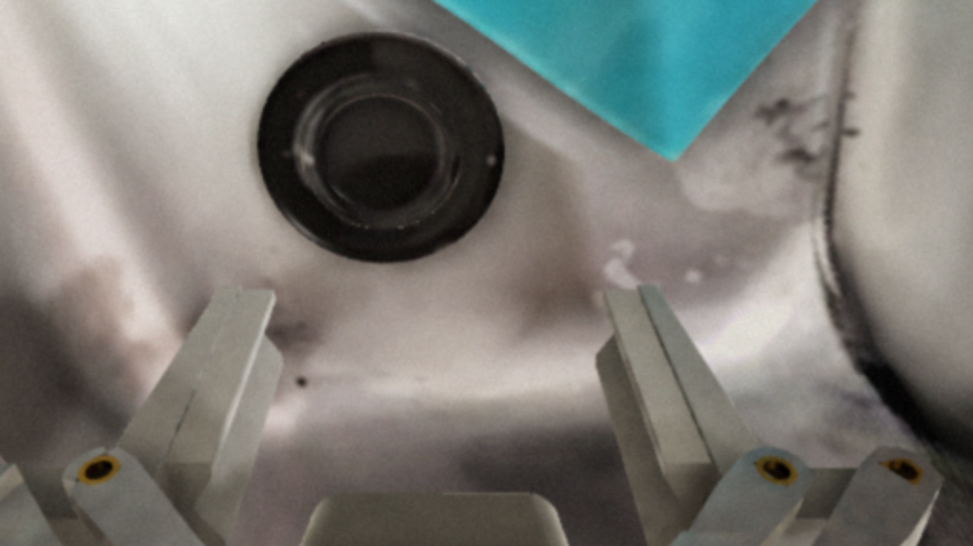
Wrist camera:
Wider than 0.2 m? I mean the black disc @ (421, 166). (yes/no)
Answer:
No.
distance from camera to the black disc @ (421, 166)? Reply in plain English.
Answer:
I'd say 0.255 m.
